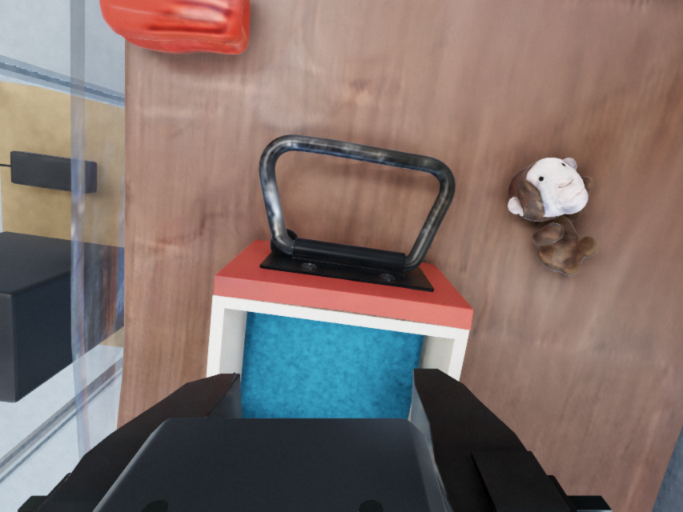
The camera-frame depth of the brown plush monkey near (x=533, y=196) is 8.8 in.
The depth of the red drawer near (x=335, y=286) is 7.2 in.
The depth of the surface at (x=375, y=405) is 9.3 in.
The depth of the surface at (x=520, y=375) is 10.9 in.
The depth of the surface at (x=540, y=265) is 10.3 in.
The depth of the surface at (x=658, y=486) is 11.6 in.
